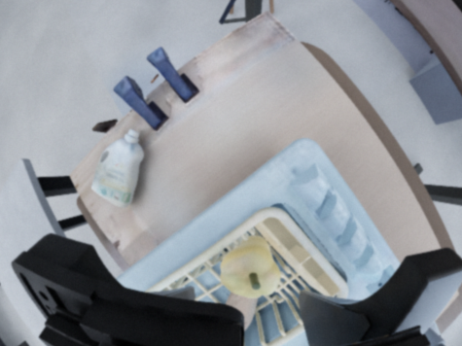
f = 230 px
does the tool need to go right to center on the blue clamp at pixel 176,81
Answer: No
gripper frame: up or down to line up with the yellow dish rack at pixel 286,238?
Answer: Down
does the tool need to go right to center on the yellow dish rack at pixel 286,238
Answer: Yes
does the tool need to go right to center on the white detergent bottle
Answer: No
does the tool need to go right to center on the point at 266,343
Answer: Yes
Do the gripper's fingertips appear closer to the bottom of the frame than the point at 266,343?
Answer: No
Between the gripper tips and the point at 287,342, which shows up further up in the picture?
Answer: The gripper tips
